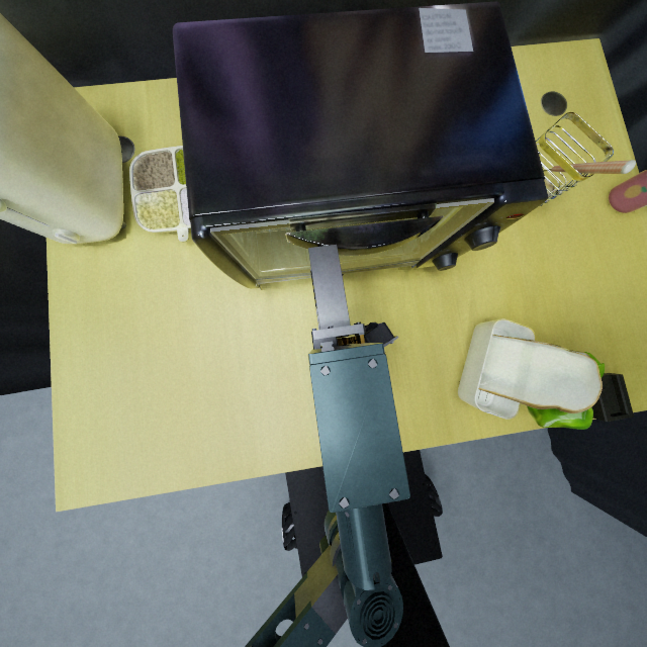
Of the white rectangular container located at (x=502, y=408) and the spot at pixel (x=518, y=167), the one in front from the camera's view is the spot at pixel (x=518, y=167).
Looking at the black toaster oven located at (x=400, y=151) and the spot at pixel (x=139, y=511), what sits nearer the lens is the black toaster oven located at (x=400, y=151).
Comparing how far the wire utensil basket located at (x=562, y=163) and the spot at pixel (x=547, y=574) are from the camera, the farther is the spot at pixel (x=547, y=574).
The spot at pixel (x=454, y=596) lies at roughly 102.4 centimetres from the camera.
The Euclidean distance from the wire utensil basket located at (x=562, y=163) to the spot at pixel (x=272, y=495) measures 148.5 centimetres.
